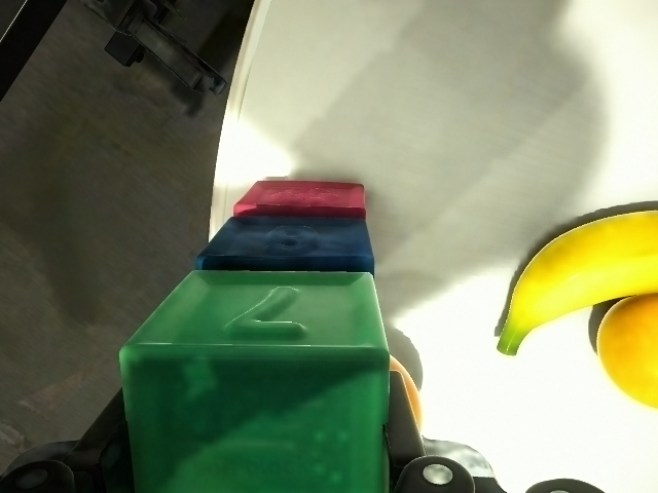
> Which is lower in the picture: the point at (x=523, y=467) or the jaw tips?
the point at (x=523, y=467)
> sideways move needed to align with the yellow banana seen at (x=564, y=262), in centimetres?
right: 12.6 cm
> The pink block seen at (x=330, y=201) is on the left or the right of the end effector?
right
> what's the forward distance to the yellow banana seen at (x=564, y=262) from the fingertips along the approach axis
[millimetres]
115 mm
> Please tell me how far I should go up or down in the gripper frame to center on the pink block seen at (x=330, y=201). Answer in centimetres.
up: 3.5 cm
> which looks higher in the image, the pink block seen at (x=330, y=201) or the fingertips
the pink block seen at (x=330, y=201)
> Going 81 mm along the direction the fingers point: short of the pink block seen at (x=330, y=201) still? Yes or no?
yes
